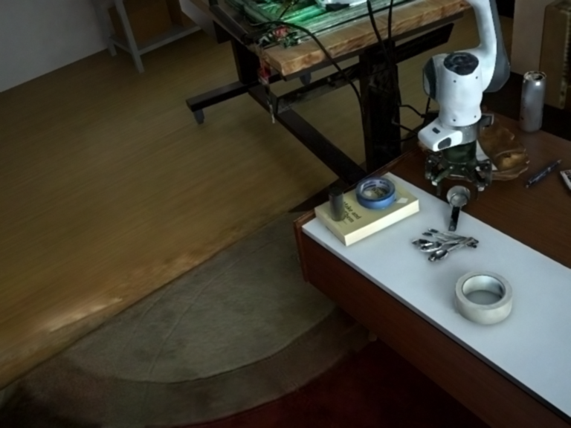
The depth of the silver can located at <531, 98> is 1.65 m.
Seen from the camera, the blue tape roll located at <382, 182> lies at a depth of 1.56 m.
The direct distance between the silver can located at <531, 98> and the book located at <361, 227> works out to 0.59 m.
The white tape roll located at <497, 283> has a depth from the camera of 1.28 m.
When the book located at <361, 227> and the surface at <159, 269> are compared by distance to the camera, the closer is the book located at <361, 227>.
From the camera's viewpoint, the closer of the surface at <475, 331> and the surface at <555, 62> is the surface at <475, 331>.
The range from the camera to the surface at <276, 12> is 1.79 m.
